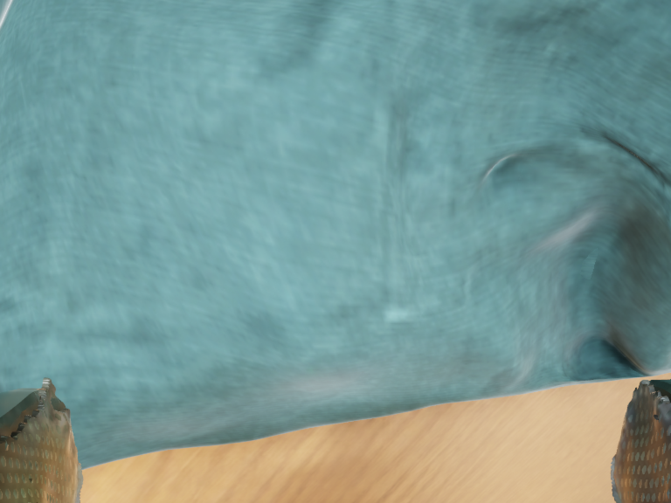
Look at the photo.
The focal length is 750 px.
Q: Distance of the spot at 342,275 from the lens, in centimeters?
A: Depth: 13.7 centimeters.
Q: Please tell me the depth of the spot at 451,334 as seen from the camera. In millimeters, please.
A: That's 153 millimeters.
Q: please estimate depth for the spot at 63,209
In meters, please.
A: That's 0.132 meters.
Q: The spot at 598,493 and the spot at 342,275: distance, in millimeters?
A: About 156 millimeters, straight-line.
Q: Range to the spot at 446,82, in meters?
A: The camera is 0.123 meters from the spot at 446,82.
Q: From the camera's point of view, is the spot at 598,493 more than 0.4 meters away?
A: no
